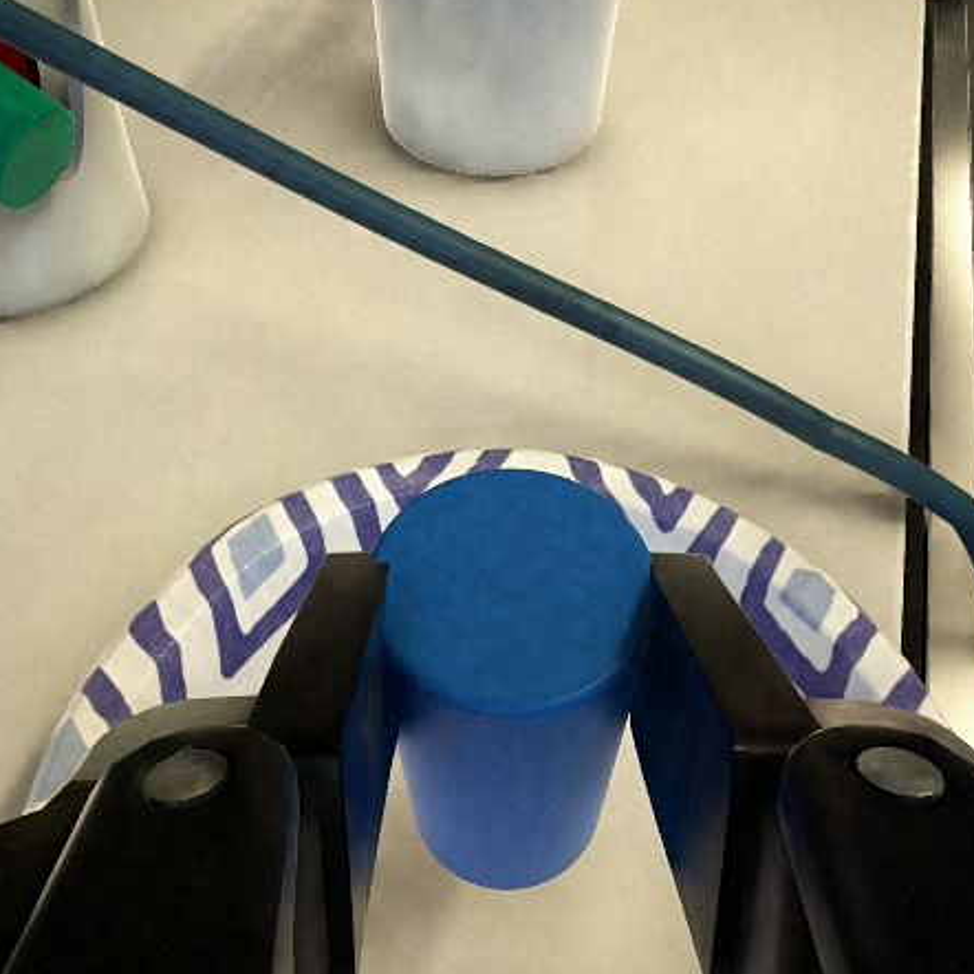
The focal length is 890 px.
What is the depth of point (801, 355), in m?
0.249
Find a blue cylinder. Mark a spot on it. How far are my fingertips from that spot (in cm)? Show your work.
Where the fingertips would meet: at (508, 636), depth ~ 9.8 cm
Blue cylinder: at (534, 693), depth ~ 8.1 cm
Forward = object depth - fingertip depth = 8.1 - 9.8 = -1.7 cm
Right of the fingertips ~ 0.2 cm
Down from the fingertips ~ 0.3 cm
Distance = sqrt(forward**2 + right**2 + down**2) = sqrt((-1.7)**2 + 0.2**2 + 0.3**2) = 1.7 cm
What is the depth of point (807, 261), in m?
0.274
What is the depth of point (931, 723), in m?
0.067
